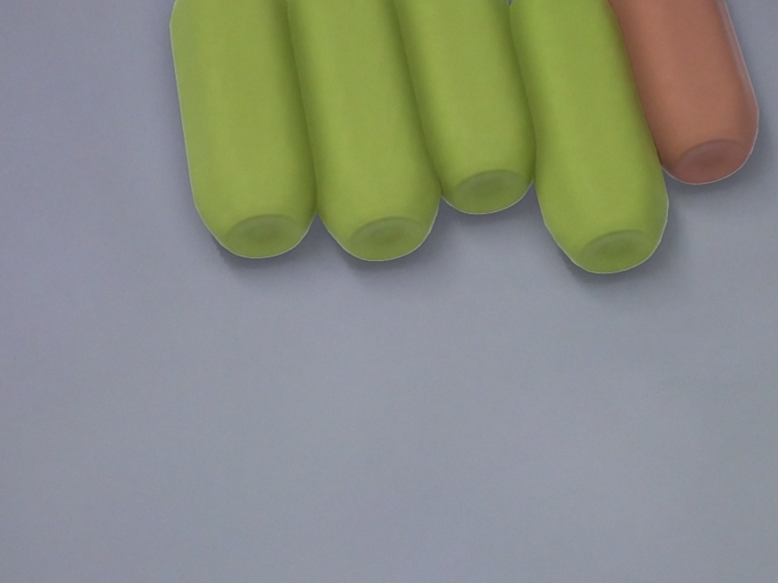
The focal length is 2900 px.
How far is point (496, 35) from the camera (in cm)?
47.7
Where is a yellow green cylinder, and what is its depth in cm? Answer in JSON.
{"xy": [362, 137], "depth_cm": 46.5}
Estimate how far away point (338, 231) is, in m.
0.465
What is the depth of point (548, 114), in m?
0.471
